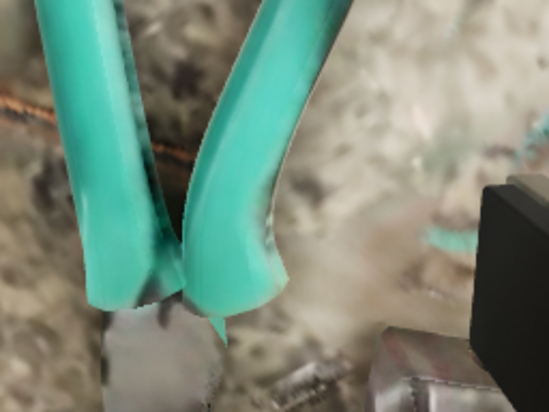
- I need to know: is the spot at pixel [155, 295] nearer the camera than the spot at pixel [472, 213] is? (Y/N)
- Y
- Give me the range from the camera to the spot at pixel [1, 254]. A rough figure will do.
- 0.14 m
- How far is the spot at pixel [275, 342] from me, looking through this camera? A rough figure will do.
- 0.15 m
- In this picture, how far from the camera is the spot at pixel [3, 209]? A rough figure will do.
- 0.14 m
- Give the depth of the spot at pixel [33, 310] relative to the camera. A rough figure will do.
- 0.14 m
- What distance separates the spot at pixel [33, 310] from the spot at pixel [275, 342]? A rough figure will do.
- 0.05 m
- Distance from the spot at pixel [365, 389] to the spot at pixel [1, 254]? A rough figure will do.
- 0.08 m
